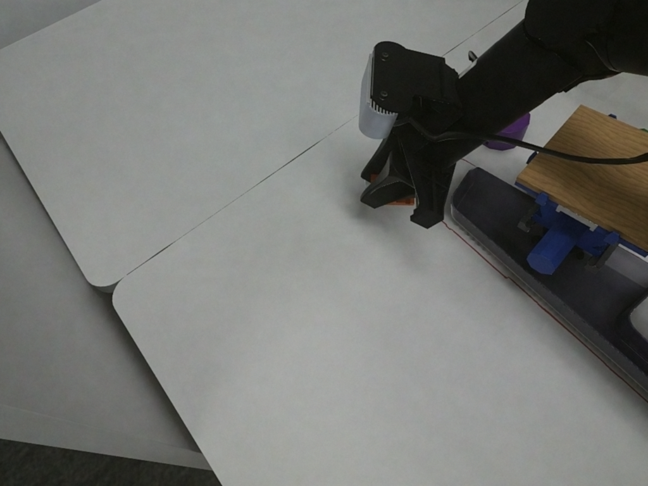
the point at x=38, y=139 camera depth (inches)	24.9
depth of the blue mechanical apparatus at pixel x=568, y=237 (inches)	14.3
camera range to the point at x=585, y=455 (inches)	14.0
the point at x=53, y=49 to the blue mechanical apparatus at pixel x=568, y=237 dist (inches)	34.2
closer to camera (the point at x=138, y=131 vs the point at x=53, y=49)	point at x=138, y=131
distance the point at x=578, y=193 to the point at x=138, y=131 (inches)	22.4
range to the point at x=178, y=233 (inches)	20.4
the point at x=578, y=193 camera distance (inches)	13.4
